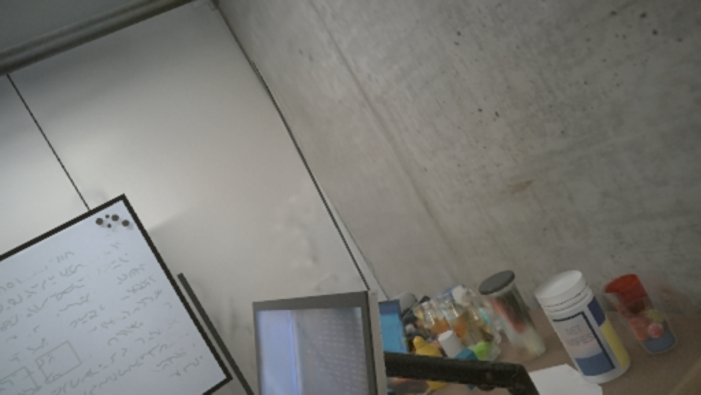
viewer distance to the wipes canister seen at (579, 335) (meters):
1.119
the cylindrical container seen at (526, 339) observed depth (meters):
1.357
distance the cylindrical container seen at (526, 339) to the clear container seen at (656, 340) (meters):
0.315
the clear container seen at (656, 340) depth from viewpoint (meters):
1.105
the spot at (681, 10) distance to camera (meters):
0.899
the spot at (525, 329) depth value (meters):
1.355
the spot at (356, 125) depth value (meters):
2.080
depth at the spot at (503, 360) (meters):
1.451
